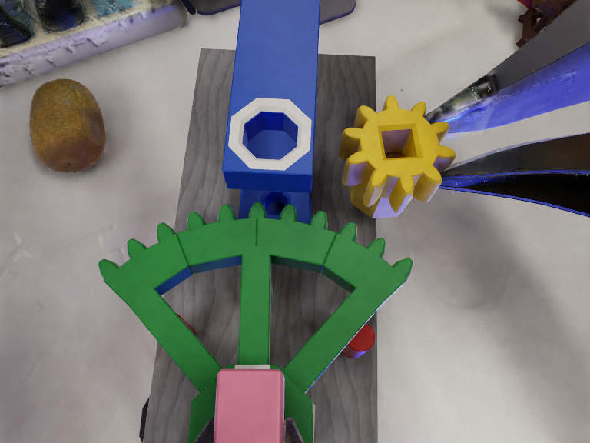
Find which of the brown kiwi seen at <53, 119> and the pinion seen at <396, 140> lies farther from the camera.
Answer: the brown kiwi
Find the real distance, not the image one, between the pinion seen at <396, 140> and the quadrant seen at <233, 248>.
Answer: about 2.4 inches
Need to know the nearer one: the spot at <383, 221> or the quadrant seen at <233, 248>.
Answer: the quadrant seen at <233, 248>
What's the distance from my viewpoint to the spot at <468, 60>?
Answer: about 17.6 inches
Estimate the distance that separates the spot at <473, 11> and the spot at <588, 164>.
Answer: about 15.4 inches
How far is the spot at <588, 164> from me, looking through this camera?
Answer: about 5.2 inches
